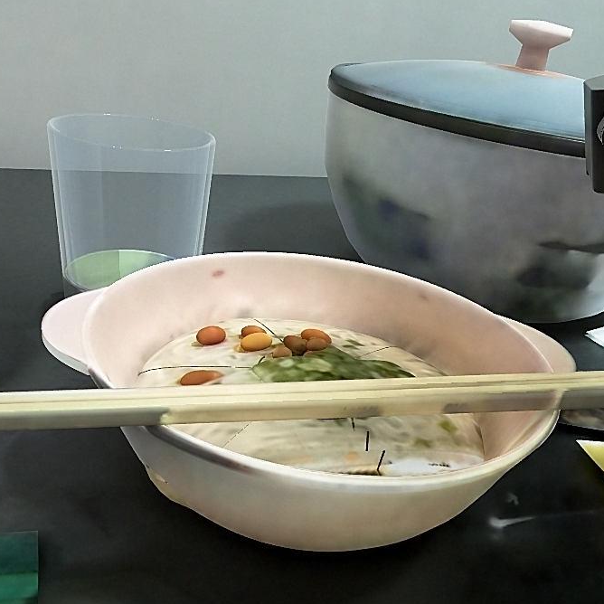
Query: Is distance camera to the spot at pixel 168,333 smaller than 20 centimetres? Answer yes or no.
Result: no
Query: What's the range from the camera to the wooden chopstick seen at 481,402 in centimetres? Number only.
Result: 19.7
Query: Compute the depth of the glass pot lid seen at 504,102 in camera coordinates. Answer in centimetres. Number only.
Result: 35.5
Query: Looking at this photo, would you say the spot at pixel 72,592 is nearer to the camera than the spot at pixel 420,276? Answer yes or no.
Result: yes
Query: Looking at this photo, what's the depth of the spot at pixel 324,324 in centimetres? Number only.
Result: 30.5
Query: What's the camera-distance offset of the spot at pixel 590,327 beyond the spot at pixel 210,502 in centimetres? Number only.
Result: 24.0
Query: Estimate how far from the lens the spot at pixel 415,164 is. Answer in centimetres. Number only.
Result: 36.5
